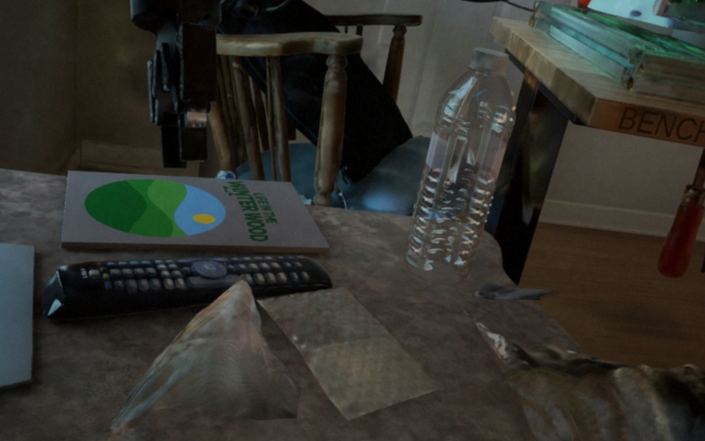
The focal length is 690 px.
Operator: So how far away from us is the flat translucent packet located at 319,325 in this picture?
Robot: about 0.498 m
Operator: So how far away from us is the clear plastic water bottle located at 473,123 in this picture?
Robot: about 0.548 m
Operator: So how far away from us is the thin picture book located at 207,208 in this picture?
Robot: about 0.657 m
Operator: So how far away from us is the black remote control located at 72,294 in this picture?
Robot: about 0.457 m
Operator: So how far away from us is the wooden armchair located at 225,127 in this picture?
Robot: about 1.072 m
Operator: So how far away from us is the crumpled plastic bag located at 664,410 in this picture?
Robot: about 0.427 m
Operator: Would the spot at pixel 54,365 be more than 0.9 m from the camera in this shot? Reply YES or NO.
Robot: NO
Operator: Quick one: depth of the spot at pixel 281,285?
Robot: about 0.534 m
